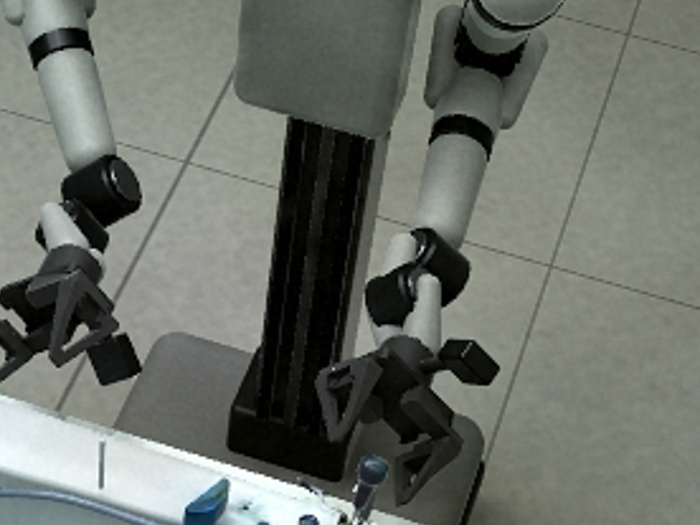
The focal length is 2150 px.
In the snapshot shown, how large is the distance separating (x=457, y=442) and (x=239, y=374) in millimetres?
950

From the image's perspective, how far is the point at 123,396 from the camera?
3.09m

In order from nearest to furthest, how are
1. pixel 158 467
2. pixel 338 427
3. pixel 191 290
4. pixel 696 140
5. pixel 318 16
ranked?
pixel 158 467
pixel 338 427
pixel 318 16
pixel 191 290
pixel 696 140

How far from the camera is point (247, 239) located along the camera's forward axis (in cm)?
333.7

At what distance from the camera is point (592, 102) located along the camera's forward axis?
143.53 inches

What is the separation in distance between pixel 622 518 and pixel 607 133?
0.80 m

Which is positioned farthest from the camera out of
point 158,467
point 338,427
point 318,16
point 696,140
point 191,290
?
point 696,140

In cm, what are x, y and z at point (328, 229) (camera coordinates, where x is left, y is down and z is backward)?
(2.5, -3.8, -247.7)

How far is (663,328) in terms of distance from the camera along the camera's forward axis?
330.1cm

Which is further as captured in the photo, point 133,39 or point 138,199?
point 133,39

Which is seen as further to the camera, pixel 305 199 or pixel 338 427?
pixel 305 199

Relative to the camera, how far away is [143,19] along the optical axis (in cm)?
367.5

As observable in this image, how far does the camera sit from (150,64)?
359.6 centimetres

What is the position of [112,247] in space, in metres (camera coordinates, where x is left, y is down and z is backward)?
(0.364, -0.024, -3.295)

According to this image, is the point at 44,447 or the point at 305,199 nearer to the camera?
the point at 44,447

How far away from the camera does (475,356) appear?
1907 millimetres

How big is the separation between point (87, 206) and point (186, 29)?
1.60 meters

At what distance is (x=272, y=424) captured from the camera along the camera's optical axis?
2.73 meters

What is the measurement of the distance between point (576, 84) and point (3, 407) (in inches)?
79.91

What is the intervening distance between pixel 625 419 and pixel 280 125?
2.548 ft

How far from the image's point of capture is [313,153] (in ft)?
7.88

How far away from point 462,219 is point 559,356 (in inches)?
46.09

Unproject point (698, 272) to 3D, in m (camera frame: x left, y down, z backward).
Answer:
(-0.544, 0.016, -3.393)
